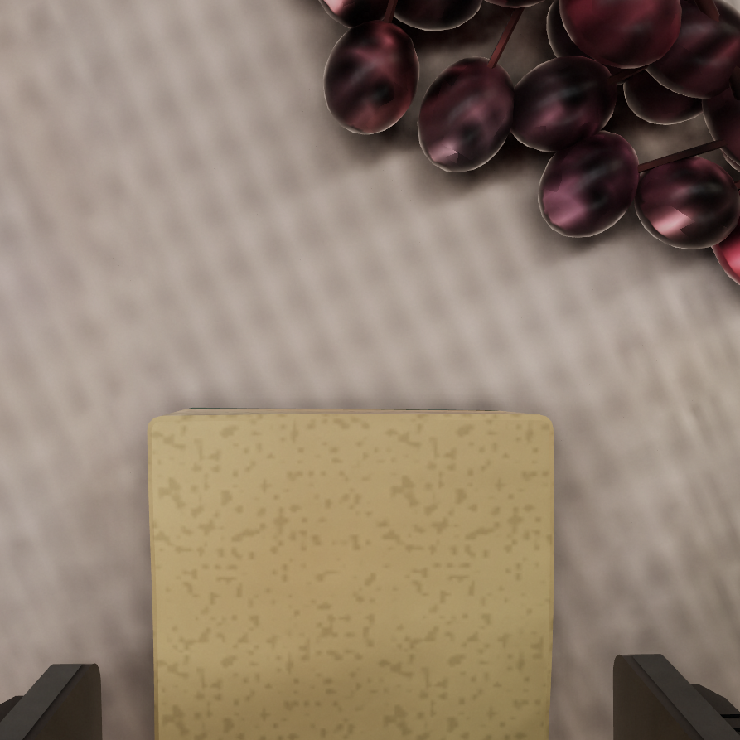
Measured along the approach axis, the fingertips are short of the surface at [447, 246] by 2.4cm.
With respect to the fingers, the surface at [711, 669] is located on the right.
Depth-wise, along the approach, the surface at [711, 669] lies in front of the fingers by 2.5cm.
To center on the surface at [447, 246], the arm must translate right.
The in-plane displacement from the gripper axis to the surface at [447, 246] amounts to 1.8cm right and 8.1cm up.
